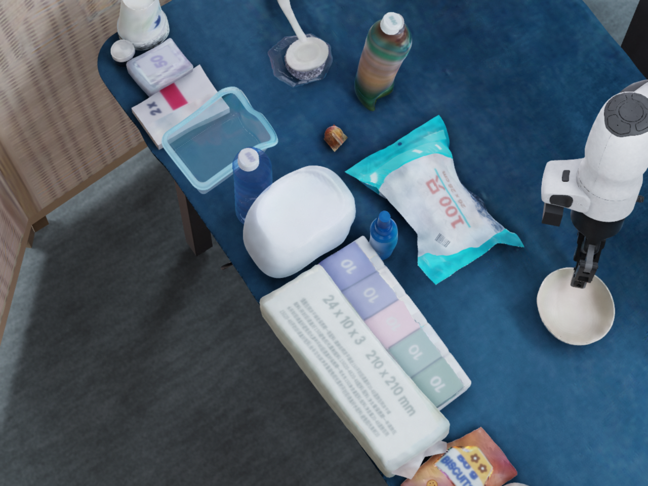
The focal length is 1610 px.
depth reading for the long white tissue pack at (306,305): 2.33 m
the clear bottle at (253,168) to the long white tissue pack at (306,305) dist: 0.22 m
the translucent blue tray at (209,130) distance from the beige bowl at (586,312): 0.63 m
camera range to the translucent blue tray at (209,130): 2.44 m
the small round jar at (123,50) to the white plastic tub at (283,246) dist: 0.44 m
the white plastic package at (430,177) ↔ the surface at (536,324) distance: 0.27 m
the small round jar at (123,50) z distance from camera: 2.50 m
